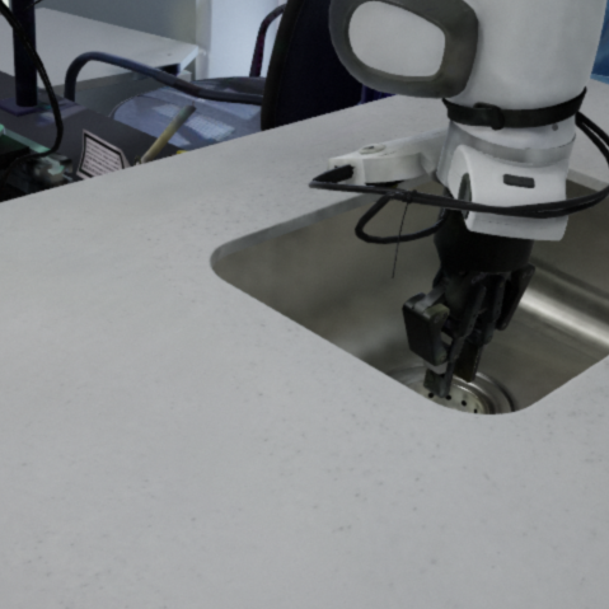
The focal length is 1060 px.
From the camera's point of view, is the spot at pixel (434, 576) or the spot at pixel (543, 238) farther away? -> spot at pixel (543, 238)
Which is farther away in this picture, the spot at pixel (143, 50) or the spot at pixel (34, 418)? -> spot at pixel (143, 50)
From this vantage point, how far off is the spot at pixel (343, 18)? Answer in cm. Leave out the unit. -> 70.0
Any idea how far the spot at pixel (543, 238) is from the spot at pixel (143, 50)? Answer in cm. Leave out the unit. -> 195.6
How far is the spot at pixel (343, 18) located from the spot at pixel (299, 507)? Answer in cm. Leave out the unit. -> 34.2
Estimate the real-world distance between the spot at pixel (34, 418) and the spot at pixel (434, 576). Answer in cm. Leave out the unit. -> 23.1
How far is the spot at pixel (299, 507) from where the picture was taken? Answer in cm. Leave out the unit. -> 52.0
